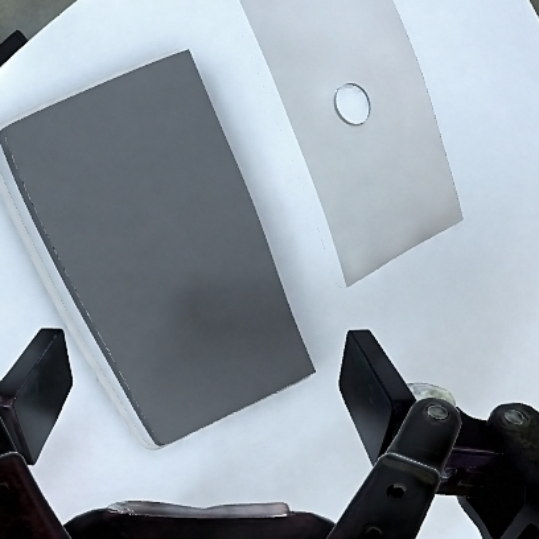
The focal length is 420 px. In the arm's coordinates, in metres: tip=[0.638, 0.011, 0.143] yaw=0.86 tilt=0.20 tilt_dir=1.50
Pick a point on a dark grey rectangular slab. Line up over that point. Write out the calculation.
Dark grey rectangular slab: pixel (179, 320)
Going straight down, the gripper lands at: (189, 295)
Error right in the image ≈ -0.004 m
Error up in the image ≈ -0.010 m
Image right, in the arm's axes = (cos(yaw), sin(yaw)) = (cos(0.86), sin(0.86)) = (0.652, 0.758)
Image up, in the arm's axes = (-sin(yaw), cos(yaw)) = (-0.758, 0.652)
Move = error right × image right + error up × image up = -0.004 × (0.652, 0.758) + (-0.010) × (-0.758, 0.652) = (0.005, -0.010) m
Target = tip + move = (0.638, 0.011) + (0.005, -0.010) = (0.643, 0.001) m
Distance to move = √(0.005² + (-0.010)²) = 0.011 m
Lined up already (within 0.02 m)? 0.011 < 0.02, so yes
